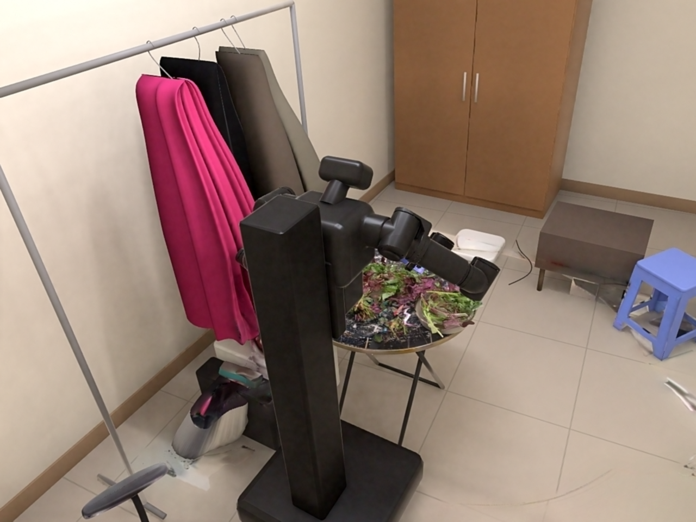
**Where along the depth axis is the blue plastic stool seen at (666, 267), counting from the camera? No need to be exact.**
It's 2.9 m away.

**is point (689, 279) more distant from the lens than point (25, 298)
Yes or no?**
Yes

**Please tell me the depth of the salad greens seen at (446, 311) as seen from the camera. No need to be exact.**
That's 2.1 m.

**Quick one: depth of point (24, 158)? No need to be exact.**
I'd estimate 2.1 m.

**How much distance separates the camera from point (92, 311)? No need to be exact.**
Around 2.5 m.

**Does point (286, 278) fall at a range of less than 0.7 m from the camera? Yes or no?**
No

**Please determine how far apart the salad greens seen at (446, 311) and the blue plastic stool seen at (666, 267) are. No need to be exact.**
Best guess: 1.5 m.

